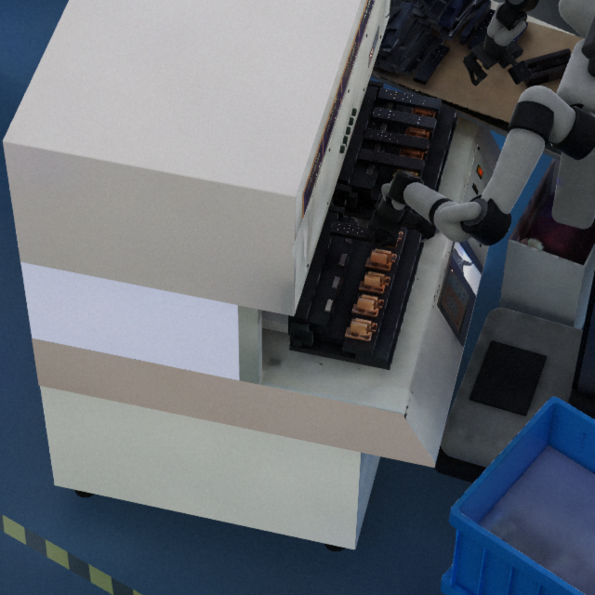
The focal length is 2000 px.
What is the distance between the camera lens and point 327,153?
4240 millimetres

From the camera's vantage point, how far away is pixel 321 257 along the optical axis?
177.46 inches

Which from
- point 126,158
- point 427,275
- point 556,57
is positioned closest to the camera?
point 126,158

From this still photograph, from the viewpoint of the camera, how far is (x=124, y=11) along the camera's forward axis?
167.94 inches

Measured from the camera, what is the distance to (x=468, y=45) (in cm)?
505.9

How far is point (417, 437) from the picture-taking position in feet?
14.592

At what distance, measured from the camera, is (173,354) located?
174.61 inches

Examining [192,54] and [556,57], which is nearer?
[192,54]

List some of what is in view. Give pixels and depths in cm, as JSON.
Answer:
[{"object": "blue crate", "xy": [478, 554], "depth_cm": 441.5}]

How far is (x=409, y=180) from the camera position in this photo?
4.228m

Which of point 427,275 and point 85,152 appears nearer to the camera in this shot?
point 85,152

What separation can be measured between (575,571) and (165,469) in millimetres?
1022

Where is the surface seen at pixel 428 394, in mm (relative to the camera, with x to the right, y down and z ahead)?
(295, 220, 4520)

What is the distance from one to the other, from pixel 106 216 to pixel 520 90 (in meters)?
1.309

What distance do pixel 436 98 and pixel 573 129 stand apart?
0.925m

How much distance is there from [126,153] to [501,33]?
1.078 m

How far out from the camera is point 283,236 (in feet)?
13.235

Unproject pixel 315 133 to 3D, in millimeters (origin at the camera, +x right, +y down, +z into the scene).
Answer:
(37, -332, 4043)
